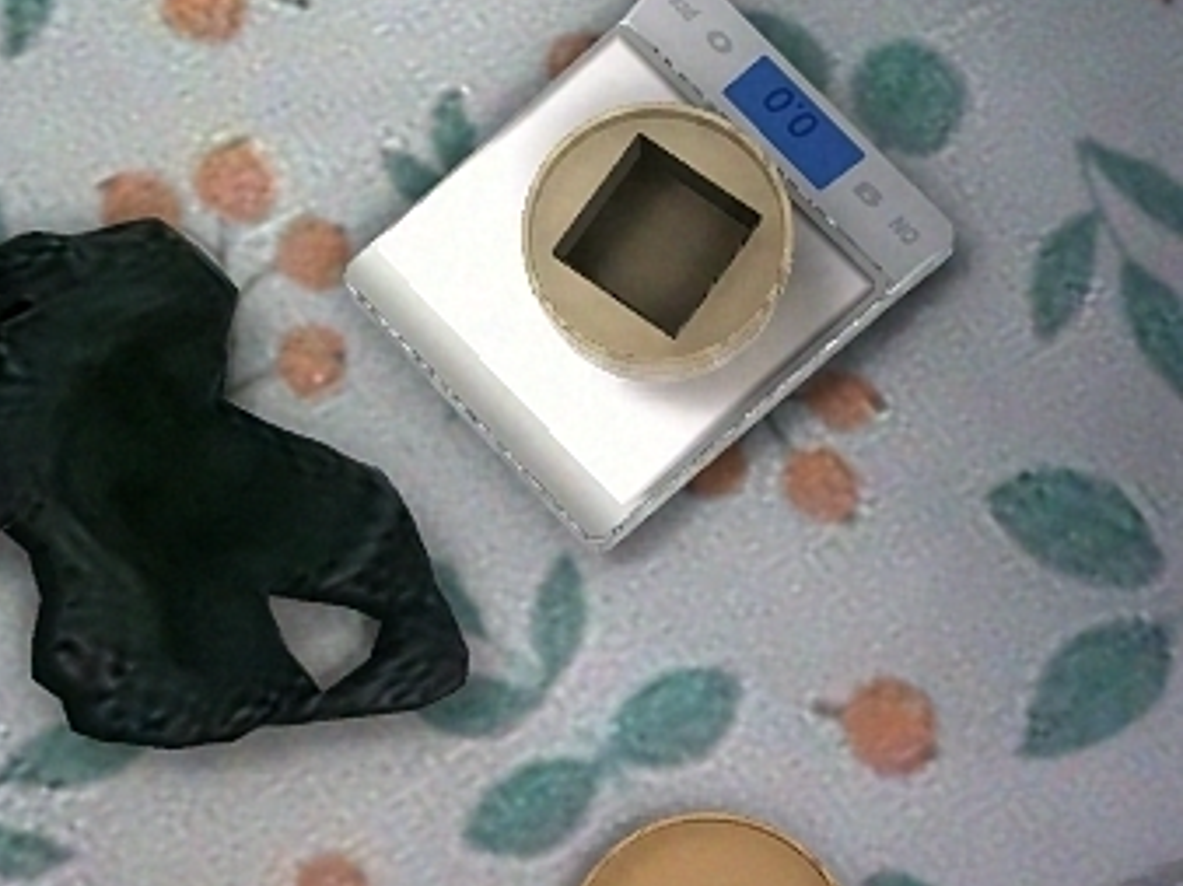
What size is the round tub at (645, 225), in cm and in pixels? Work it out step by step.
Actual span ≈ 7.1 cm
Edge pixels: (658, 102), (658, 381)
Span in the image = 381 − 102 = 279 px
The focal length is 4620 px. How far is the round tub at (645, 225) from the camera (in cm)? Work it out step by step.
Depth = focal length × actual span ÷ span in the image = 4620 × 7.1 ÷ 279 = 117.6 cm
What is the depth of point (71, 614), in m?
1.172
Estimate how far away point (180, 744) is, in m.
1.166
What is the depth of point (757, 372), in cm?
117.4
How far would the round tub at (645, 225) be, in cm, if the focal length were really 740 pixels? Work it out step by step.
Depth = focal length × actual span ÷ span in the image = 740 × 7.1 ÷ 279 = 18.8 cm
